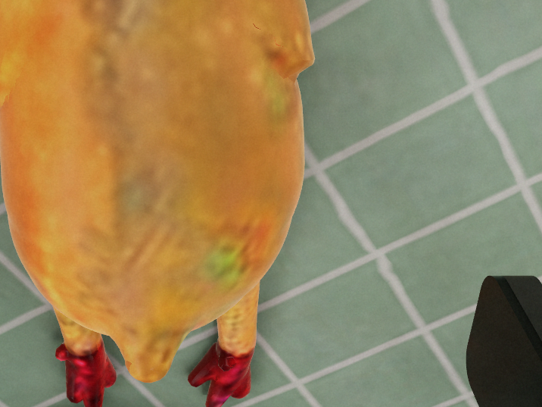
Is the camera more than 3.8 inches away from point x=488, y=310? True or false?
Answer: true
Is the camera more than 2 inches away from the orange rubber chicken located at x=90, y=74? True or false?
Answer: true
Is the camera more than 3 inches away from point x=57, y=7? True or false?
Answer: true
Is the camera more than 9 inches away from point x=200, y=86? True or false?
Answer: false
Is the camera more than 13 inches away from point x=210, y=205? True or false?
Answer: false
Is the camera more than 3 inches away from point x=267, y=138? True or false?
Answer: true
